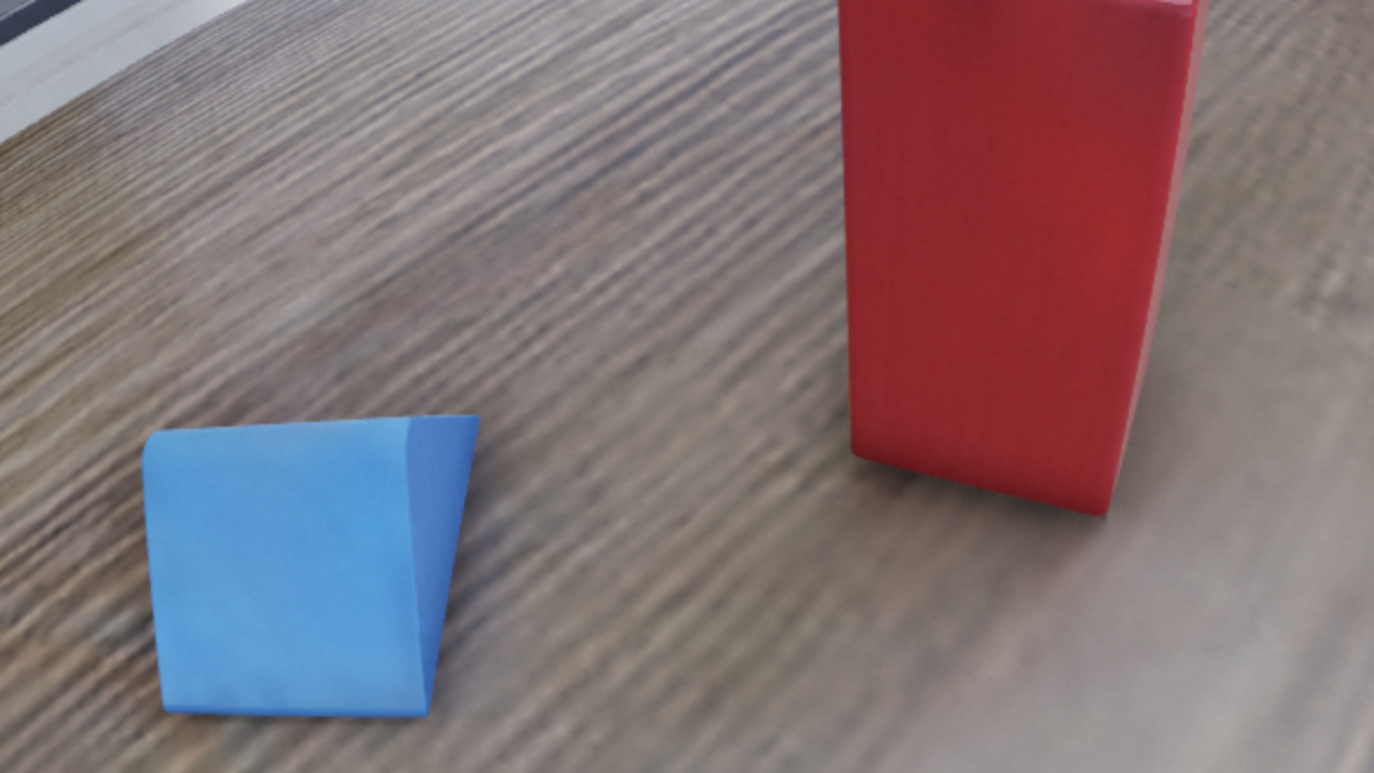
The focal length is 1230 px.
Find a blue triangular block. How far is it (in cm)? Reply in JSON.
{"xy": [258, 514], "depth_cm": 11.2}
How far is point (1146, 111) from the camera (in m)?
0.09
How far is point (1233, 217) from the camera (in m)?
0.16
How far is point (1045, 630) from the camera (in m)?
0.12
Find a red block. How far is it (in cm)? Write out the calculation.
Position in the image: (960, 130)
Edge pixels: (841, 153), (1178, 201)
Size in pixels = √((1178 - 841)² + (201 - 153)²) = 340 px
Physical size ≈ 2.9 cm
Depth = focal length × physical size / size in pixels = 1230 × 2.9 / 340 = 10.5 cm
